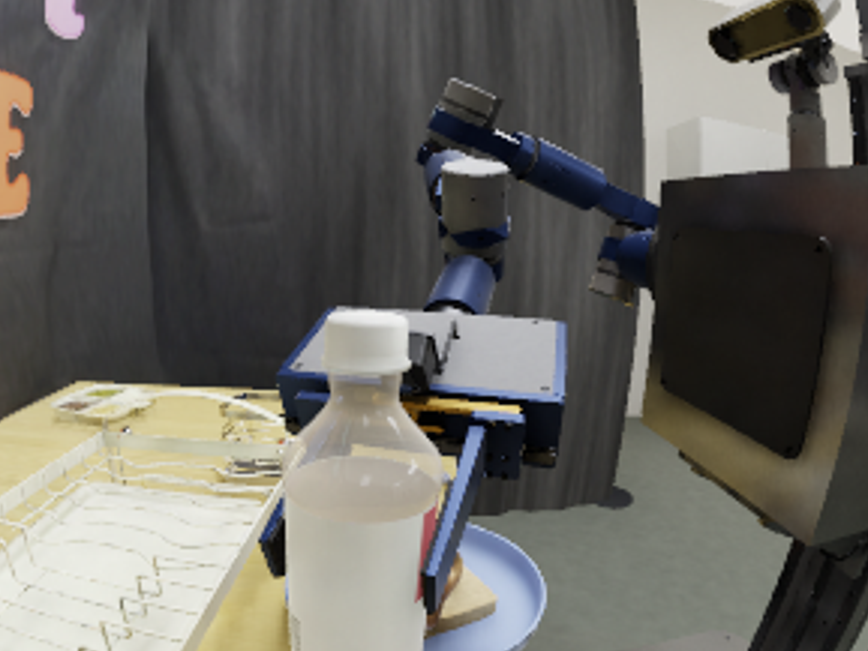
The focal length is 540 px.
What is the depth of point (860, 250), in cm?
23.4
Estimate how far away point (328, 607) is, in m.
0.191
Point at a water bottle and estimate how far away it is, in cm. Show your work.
Pixel: (376, 619)
Opposite edges: (285, 545), (429, 541)
Size in pixels = √((429 - 285)² + (545 - 541)²) = 144 px
Physical size ≈ 5.4 cm
Distance = focal length × physical size / size in pixels = 540 × 5.4 / 144 = 20.2 cm
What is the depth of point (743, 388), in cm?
36.6
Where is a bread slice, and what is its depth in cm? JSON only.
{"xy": [479, 598], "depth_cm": 40.3}
